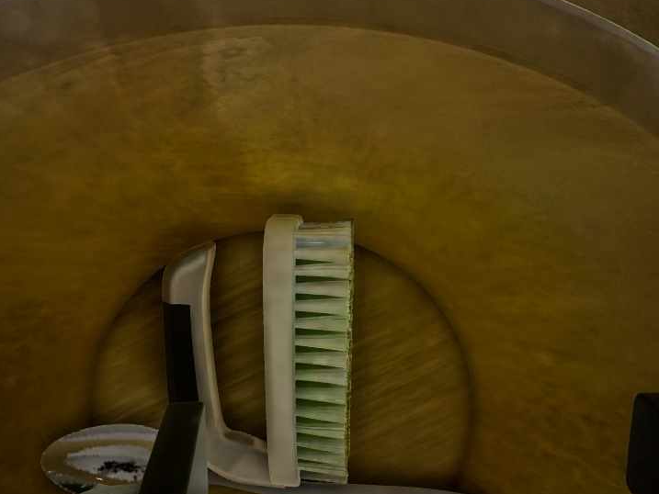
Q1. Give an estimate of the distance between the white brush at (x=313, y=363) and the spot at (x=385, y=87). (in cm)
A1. 10.9 cm

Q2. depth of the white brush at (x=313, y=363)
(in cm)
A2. 26.4 cm

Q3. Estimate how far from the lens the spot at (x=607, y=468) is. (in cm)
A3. 26.9 cm

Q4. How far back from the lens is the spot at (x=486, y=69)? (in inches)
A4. 6.4 in

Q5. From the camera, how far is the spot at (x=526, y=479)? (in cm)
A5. 29.9 cm

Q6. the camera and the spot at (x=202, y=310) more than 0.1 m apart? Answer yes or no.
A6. yes

